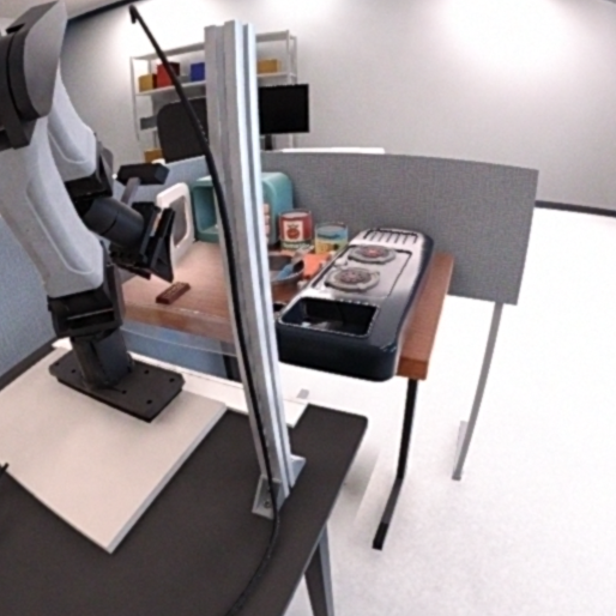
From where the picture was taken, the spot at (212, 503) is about 0.314 m away.
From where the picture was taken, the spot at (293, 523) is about 0.295 m away.
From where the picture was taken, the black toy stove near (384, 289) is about 0.561 m away.
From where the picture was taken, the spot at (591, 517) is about 0.867 m away.
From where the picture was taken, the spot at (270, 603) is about 0.231 m away.
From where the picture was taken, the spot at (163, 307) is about 0.616 m away.
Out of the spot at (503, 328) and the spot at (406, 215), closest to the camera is the spot at (406, 215).
